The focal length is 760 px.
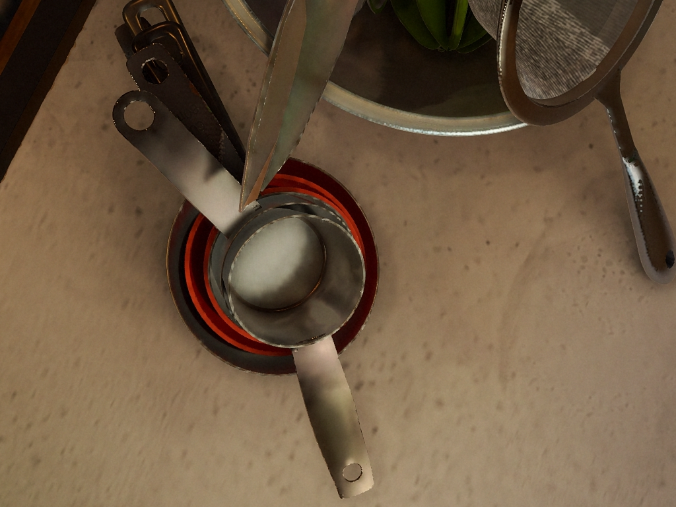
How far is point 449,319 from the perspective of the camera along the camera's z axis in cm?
36.0

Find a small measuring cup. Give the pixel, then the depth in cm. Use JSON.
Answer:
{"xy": [282, 300], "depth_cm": 32.1}

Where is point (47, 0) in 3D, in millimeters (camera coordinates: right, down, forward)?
(-143, -124, 373)

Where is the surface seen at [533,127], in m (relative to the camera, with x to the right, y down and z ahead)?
(0.096, -0.062, 0.374)

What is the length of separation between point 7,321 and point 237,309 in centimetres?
10.5

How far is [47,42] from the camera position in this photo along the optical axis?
37.1 cm

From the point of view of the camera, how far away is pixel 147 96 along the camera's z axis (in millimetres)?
261

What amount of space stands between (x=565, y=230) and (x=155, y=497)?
229 millimetres

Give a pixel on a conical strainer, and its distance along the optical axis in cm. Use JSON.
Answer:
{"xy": [533, 88], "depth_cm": 28.1}

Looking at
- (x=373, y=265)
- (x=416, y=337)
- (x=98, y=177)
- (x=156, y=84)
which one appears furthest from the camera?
(x=416, y=337)

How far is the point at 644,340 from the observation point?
1.241 feet

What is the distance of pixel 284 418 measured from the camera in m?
0.342

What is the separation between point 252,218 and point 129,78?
4.16 inches

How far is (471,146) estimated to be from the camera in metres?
0.368

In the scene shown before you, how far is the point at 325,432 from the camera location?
0.997 feet

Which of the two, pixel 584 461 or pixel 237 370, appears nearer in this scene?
pixel 237 370

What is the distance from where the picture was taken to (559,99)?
0.940 ft

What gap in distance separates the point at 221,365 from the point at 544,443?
0.521 ft

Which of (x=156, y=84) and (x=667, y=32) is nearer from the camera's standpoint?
(x=156, y=84)
